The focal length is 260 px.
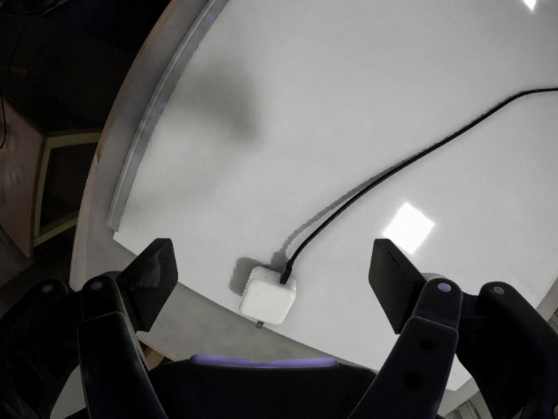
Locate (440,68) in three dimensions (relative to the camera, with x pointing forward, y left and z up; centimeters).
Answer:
(17.6, -14.7, 12.8)

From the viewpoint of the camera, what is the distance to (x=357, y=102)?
193mm

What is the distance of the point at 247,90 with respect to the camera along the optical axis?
19.4 cm

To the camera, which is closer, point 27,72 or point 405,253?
point 405,253

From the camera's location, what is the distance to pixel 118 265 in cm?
26.6

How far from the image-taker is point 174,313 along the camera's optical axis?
0.918ft

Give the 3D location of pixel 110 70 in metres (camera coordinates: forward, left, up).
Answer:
(0.881, 0.778, 0.641)

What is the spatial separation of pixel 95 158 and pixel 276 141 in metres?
0.200

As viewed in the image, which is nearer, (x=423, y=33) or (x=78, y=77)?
(x=423, y=33)

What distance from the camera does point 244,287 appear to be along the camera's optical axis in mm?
250

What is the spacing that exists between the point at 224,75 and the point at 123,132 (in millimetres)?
119

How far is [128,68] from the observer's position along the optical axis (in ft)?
2.882

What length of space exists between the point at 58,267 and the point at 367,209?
1433mm

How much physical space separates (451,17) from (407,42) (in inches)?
2.66

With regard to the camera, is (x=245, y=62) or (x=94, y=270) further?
(x=94, y=270)

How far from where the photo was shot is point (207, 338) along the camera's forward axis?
0.288 metres

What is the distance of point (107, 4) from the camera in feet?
0.640
